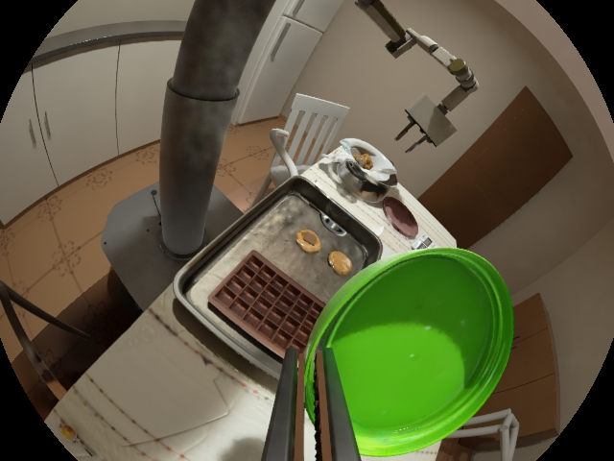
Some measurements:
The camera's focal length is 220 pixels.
Ranking the mauve dish at (x=406, y=229) and the plain flat tan dough disc at (x=336, y=263) by depth, the farther comes out as the mauve dish.
Depth-wise, of the silver pot at (x=346, y=162) and point (x=424, y=252), the nearer is point (x=424, y=252).
From the plain flat tan dough disc at (x=336, y=263) to the mauve dish at (x=406, y=229) it is 40.6 centimetres.
Comparing point (x=482, y=280) and point (x=230, y=293), the smaller distance from the camera belongs to point (x=482, y=280).
The distance between the lens and point (x=436, y=304) is 8.6 centimetres.
The camera depth at point (x=290, y=153) is 114.0 centimetres.
In camera coordinates, point (x=300, y=334) has a depth of 37.2 centimetres.
The estimated depth of point (x=506, y=350) from the camera is 6.7 centimetres.
